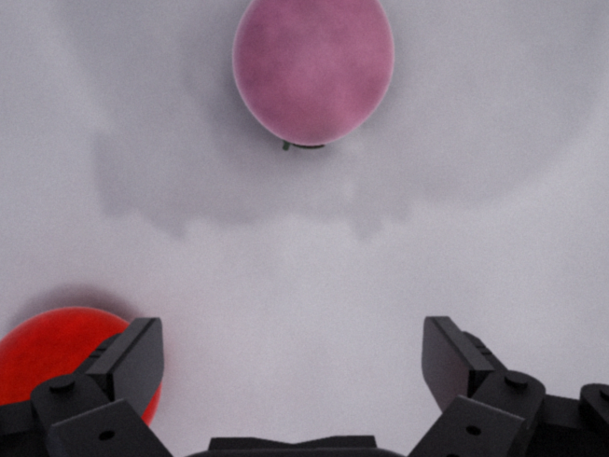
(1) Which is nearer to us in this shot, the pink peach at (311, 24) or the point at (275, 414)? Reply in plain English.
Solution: In this photo, of the pink peach at (311, 24) and the point at (275, 414), the one closer to the camera is the pink peach at (311, 24).
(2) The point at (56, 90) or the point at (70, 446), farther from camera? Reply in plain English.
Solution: Of the pair the point at (56, 90) and the point at (70, 446), the one farther out is the point at (56, 90).
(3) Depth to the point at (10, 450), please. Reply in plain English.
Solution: Relative to the camera, the point at (10, 450) sits at a depth of 8.9 cm.
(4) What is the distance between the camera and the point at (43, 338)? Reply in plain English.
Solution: The camera depth at the point at (43, 338) is 19.4 cm.
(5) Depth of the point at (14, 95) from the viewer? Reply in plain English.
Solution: The camera is separated from the point at (14, 95) by 20.4 cm.
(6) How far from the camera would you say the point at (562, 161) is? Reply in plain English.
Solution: From the lens, the point at (562, 161) is about 21.3 cm away.
